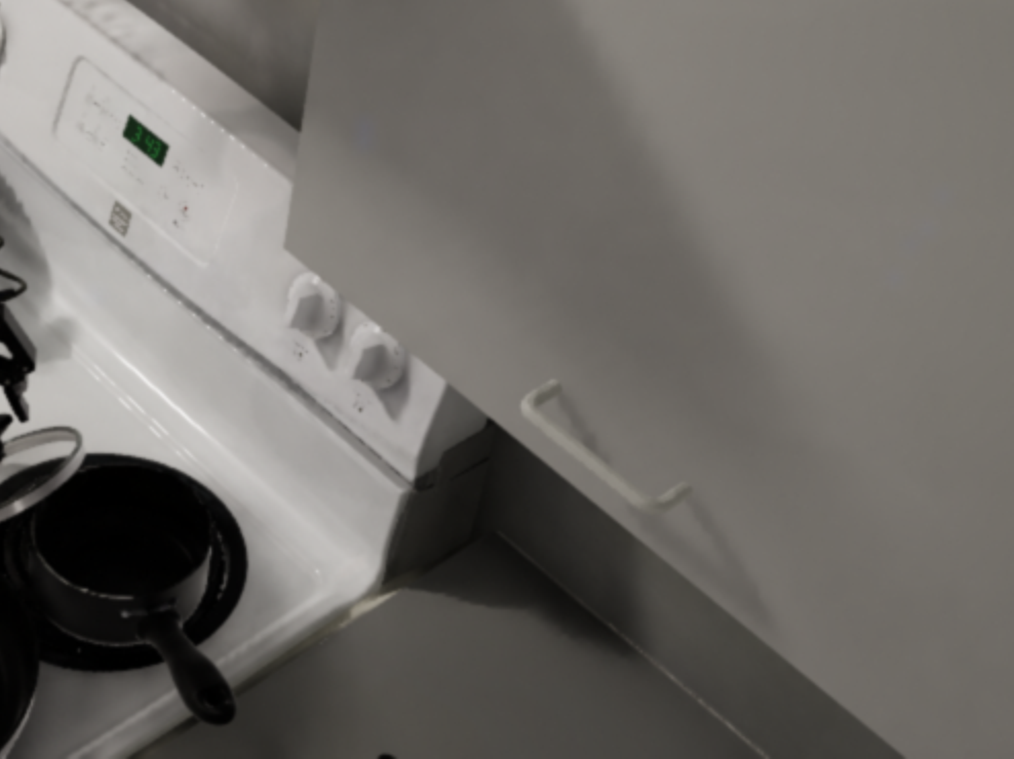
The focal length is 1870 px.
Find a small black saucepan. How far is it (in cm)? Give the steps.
Pixel: (107, 544)
Edges: (41, 610), (204, 589)
Span in the image = sqrt((204 - 41)^2 + (610 - 589)^2) = 164 px
Real span ≈ 12.9 cm
Distance = focal length * real span / span in the image = 1870 * 12.9 / 164 = 147.1 cm
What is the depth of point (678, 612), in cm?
151.7
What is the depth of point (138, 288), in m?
1.72
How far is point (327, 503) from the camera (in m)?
1.61
